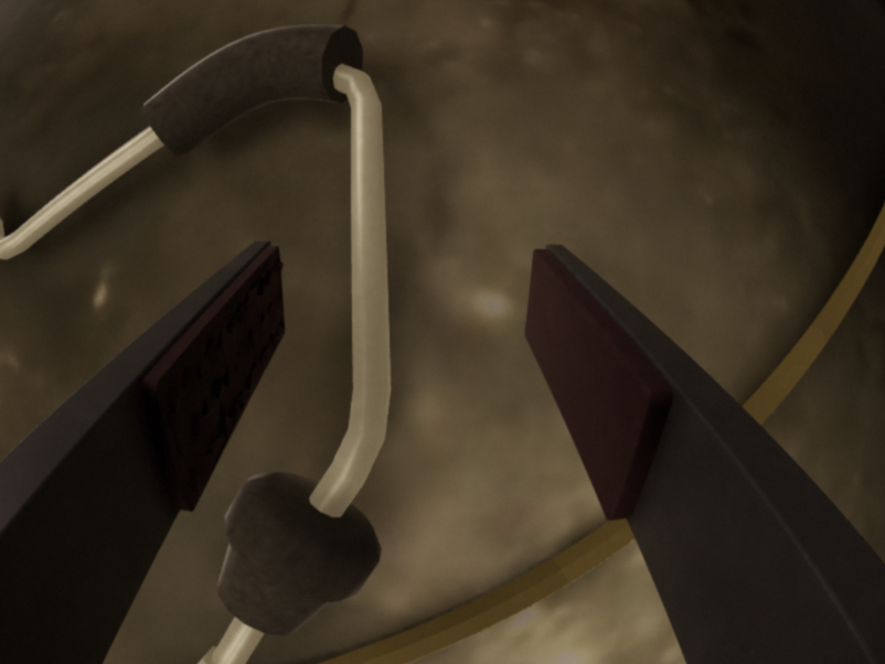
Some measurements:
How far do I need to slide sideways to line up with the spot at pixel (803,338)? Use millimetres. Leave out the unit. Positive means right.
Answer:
147
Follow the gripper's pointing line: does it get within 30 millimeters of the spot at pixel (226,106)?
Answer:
no
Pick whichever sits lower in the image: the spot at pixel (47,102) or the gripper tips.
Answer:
the gripper tips
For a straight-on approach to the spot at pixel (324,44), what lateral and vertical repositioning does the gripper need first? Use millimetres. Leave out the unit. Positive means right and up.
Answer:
(-23, 54)
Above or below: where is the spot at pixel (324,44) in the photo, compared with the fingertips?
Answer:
above
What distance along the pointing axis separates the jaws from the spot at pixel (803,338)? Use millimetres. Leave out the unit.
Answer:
32
